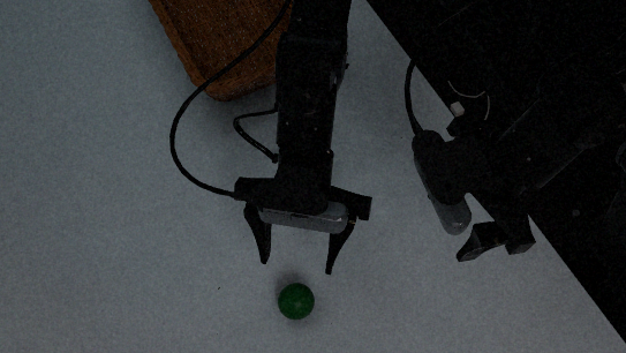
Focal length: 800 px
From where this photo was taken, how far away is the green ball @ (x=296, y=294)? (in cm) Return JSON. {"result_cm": 91}
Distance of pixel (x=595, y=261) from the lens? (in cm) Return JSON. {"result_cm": 137}
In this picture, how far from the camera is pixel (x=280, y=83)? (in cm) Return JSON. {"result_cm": 78}
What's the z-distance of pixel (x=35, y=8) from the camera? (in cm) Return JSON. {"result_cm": 122}
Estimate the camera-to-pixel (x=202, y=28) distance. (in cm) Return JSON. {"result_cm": 118}
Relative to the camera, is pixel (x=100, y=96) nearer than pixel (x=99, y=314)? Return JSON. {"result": false}
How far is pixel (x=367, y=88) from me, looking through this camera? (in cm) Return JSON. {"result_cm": 112}
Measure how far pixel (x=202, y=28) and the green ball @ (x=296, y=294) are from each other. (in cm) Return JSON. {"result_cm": 46}
